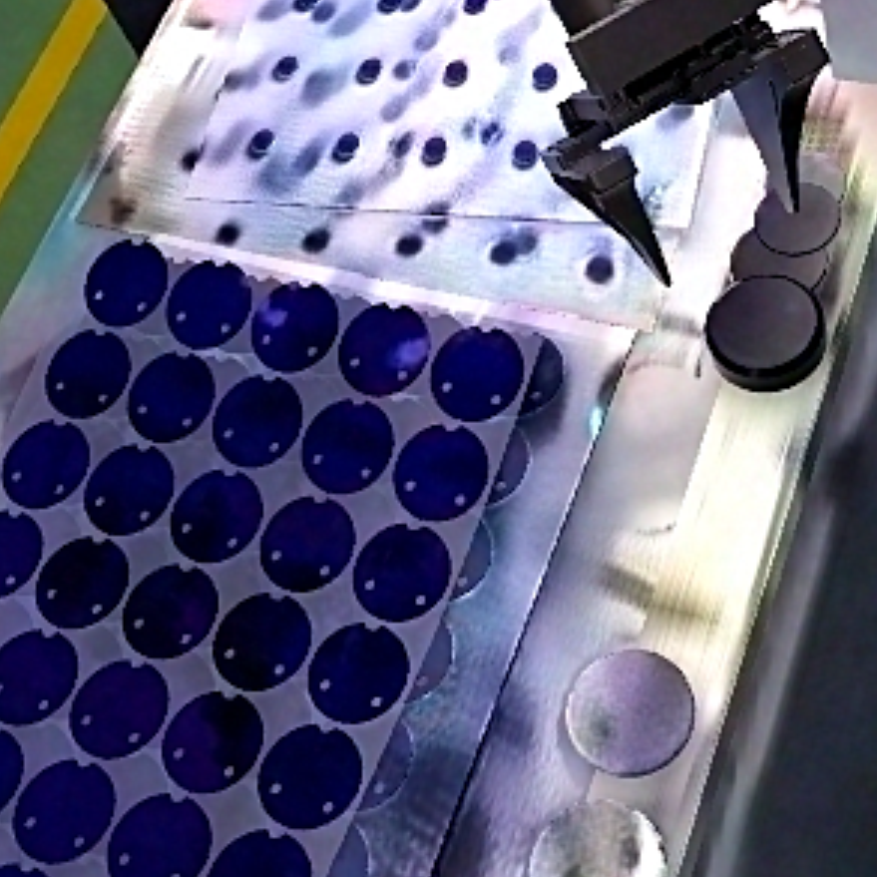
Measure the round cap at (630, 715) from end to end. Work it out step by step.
Real span ≈ 5.7 cm
Opposite edges: (630, 649), (630, 778)
Apparent span = 778 − 649 = 129 px
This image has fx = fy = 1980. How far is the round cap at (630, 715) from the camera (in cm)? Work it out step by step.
Depth = focal length × real span ÷ apparent span = 1980 × 5.7 ÷ 129 = 87.5 cm
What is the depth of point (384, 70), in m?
1.11
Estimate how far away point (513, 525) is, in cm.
93.5
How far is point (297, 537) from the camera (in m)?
0.95
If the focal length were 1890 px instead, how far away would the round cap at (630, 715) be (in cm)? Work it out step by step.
Depth = focal length × real span ÷ apparent span = 1890 × 5.7 ÷ 129 = 83.5 cm
